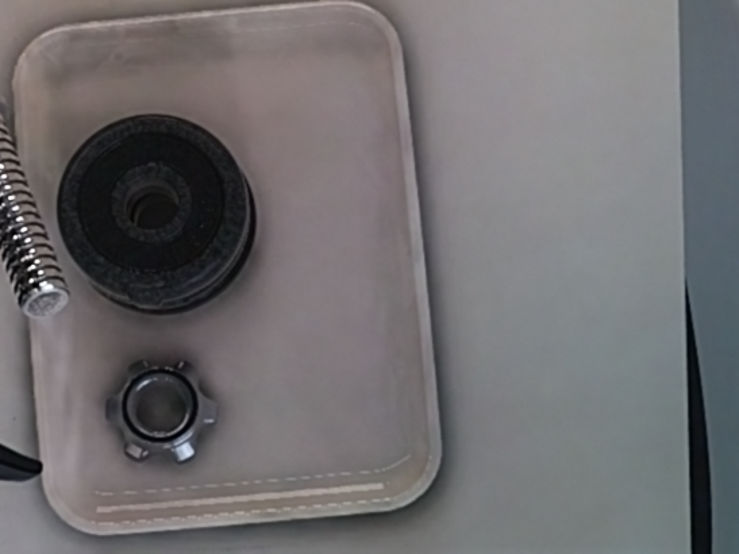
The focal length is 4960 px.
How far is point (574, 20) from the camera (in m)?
2.47
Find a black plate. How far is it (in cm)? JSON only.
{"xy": [201, 233], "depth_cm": 241.0}
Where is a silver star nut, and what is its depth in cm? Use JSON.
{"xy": [183, 441], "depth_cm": 241.1}
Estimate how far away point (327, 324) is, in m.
2.44
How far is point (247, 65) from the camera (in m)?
2.48
